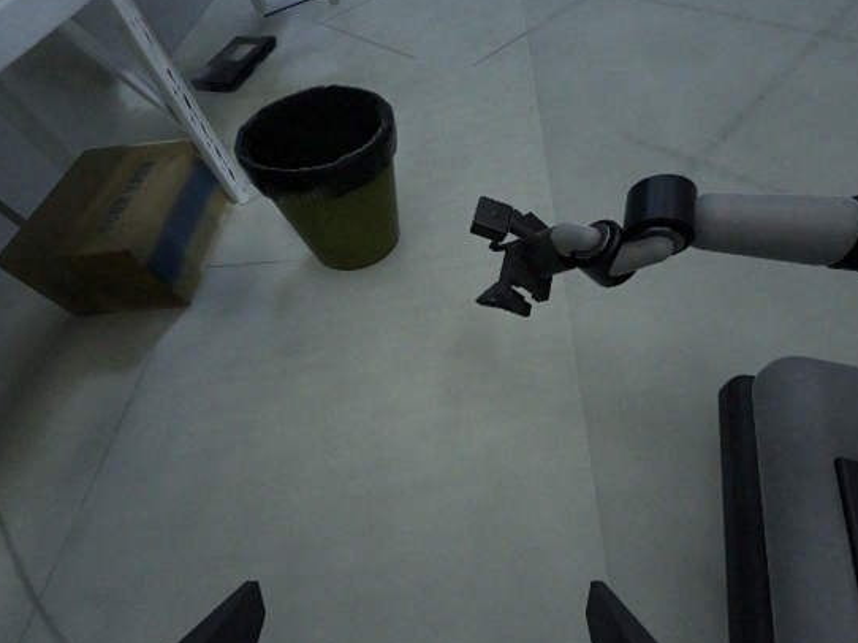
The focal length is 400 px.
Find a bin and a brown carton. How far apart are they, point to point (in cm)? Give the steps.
Bin: pixel (299, 149), depth ≈ 83.3 cm
Brown carton: pixel (124, 198), depth ≈ 81.0 cm
Difference across the image ≈ 36.4 cm
Depth difference = 83.3 - 81.0 = 2.3 cm
Straight-line distance = sqrt(difference across the image^2 + depth difference^2) = sqrt(36.4^2 + 2.3^2) = 36.5 cm
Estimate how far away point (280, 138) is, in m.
0.799
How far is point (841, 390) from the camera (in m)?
0.441
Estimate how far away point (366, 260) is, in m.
0.865
